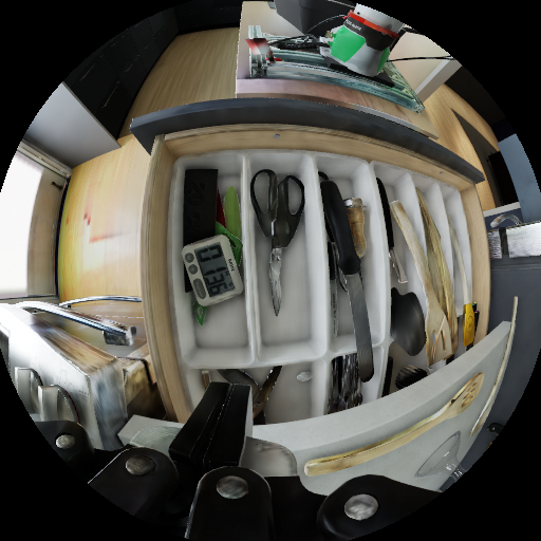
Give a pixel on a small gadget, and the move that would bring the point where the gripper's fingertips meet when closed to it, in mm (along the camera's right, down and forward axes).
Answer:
(219,280), offset (-51, -37, 178)

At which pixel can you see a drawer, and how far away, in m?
[400,142], 0.196 m

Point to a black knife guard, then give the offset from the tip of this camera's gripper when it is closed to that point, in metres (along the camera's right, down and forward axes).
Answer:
[200,197], offset (-0.082, -0.149, 0.179)

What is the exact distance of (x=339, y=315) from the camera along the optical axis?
0.899 feet

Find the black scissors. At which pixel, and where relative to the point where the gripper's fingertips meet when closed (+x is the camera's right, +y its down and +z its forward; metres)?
[271, 224], offset (0.014, -0.109, 0.187)

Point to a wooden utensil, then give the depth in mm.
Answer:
(332, 467), 100 mm

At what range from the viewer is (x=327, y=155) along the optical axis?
233 millimetres

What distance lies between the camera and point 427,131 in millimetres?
331

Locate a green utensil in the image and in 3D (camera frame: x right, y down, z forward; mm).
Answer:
(231, 220), at (-53, -69, 258)

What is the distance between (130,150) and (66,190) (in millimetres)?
723

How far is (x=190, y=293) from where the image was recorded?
0.254m

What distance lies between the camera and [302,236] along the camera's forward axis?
27.2cm

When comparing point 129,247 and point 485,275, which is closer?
point 485,275

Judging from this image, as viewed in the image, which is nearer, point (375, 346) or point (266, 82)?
point (375, 346)

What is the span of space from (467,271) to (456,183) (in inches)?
7.65

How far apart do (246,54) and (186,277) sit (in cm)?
59.8

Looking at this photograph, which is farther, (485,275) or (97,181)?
(97,181)

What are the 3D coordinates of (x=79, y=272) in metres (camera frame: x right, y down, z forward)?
(-1.335, 0.011, 0.887)

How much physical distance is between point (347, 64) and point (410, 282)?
0.517 meters

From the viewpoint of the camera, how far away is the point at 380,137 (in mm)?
198

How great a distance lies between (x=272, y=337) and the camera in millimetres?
263

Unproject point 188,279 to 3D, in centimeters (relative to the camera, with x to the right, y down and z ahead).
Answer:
(-10.6, 1.2, 23.5)

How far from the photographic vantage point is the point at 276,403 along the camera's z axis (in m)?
0.260
